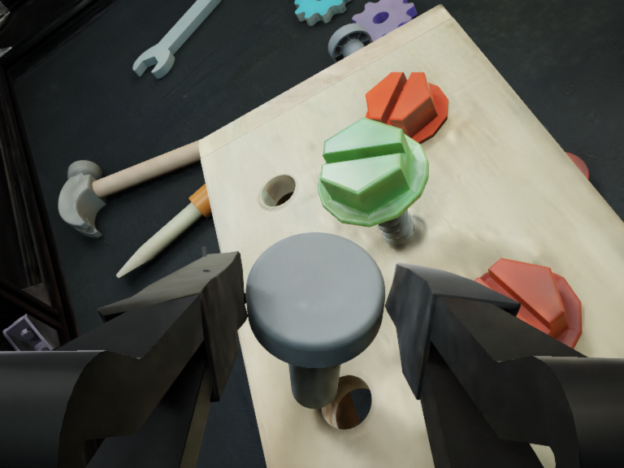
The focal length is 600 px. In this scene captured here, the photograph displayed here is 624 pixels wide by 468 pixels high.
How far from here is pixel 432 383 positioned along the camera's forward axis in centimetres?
11.1

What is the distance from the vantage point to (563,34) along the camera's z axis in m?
0.394

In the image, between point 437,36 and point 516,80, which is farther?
point 516,80

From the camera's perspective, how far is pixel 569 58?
38.1 centimetres

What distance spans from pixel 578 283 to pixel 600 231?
0.059 ft

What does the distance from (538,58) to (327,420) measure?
30.5 centimetres

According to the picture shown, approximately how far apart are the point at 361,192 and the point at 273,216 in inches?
3.02

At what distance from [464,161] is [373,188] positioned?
60mm

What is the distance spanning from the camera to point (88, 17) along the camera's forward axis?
71.7 centimetres

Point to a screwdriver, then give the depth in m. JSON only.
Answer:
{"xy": [203, 207], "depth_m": 0.428}

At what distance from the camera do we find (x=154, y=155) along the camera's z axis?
20.14 inches

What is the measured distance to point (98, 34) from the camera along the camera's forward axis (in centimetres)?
68.0

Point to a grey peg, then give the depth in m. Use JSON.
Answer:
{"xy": [305, 298], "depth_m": 0.135}

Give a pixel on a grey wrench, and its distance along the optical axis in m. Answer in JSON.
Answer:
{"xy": [145, 61], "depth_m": 0.588}

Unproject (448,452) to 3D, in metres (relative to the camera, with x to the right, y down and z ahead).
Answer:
(0.023, 0.037, 0.102)

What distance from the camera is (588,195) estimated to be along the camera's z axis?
184 mm

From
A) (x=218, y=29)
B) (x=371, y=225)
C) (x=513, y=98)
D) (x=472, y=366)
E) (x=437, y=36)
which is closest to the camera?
(x=472, y=366)

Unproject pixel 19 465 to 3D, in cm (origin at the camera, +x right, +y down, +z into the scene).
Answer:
(-3.0, 2.4, 6.1)

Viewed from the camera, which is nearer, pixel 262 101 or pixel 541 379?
pixel 541 379

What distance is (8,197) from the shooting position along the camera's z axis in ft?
1.840

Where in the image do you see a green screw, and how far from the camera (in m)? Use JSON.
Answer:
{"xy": [397, 172], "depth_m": 0.164}

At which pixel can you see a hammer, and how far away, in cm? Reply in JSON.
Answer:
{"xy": [86, 179], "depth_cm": 48.9}
